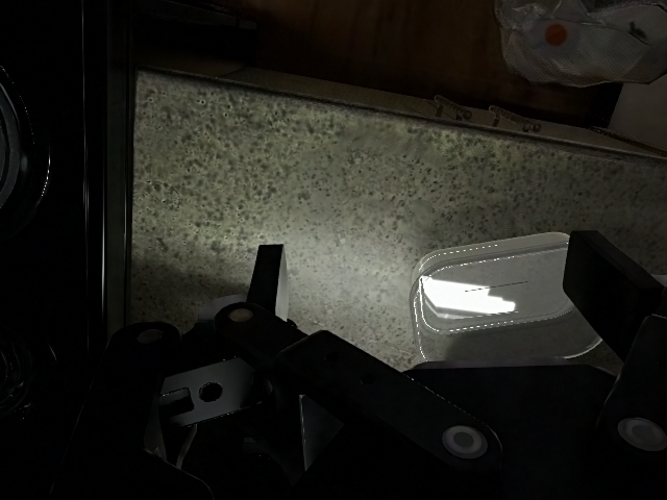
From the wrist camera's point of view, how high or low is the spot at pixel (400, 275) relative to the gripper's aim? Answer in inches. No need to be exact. down 8
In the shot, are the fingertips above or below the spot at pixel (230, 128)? below
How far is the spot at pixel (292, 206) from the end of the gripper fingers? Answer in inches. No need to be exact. 15
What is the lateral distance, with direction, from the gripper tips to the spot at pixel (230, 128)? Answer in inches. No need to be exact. left 5
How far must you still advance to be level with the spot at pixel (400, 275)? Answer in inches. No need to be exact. 14
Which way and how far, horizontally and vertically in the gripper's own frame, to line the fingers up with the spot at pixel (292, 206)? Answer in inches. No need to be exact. left 2, then down 5
